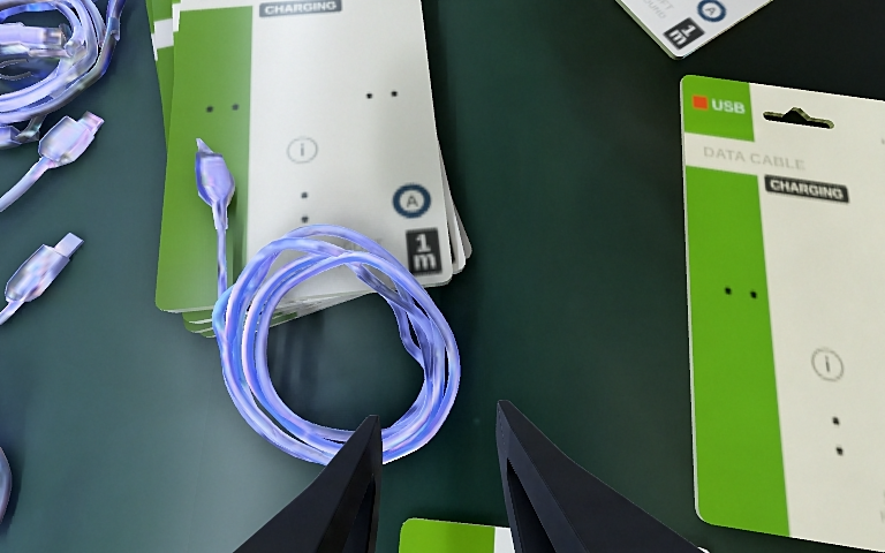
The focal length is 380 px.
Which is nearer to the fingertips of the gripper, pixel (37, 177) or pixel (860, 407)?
pixel (860, 407)
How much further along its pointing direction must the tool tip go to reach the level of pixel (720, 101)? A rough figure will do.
10cm
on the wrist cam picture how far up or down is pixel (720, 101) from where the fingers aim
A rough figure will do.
up 9cm
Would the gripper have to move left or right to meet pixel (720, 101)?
right
